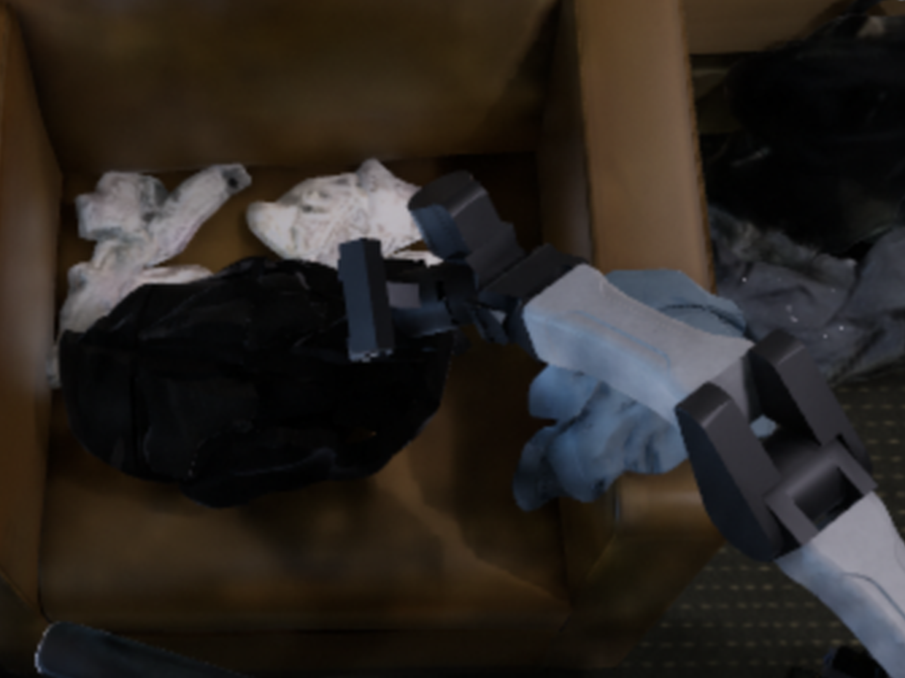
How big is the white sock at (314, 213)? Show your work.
Physical span ≈ 12.9 cm
Edges: (256, 235), (367, 195)
Apparent span = √((367 - 256)² + (235 - 195)²) = 118 px
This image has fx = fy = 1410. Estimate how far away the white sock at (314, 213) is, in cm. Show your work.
Depth = focal length · physical span / apparent span = 1410 · 12.9 / 118 = 154.1 cm
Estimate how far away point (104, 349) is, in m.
1.373
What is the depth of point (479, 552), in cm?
144.6
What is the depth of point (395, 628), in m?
1.543
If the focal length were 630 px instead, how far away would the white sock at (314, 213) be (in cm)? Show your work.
Depth = focal length · physical span / apparent span = 630 · 12.9 / 118 = 68.9 cm
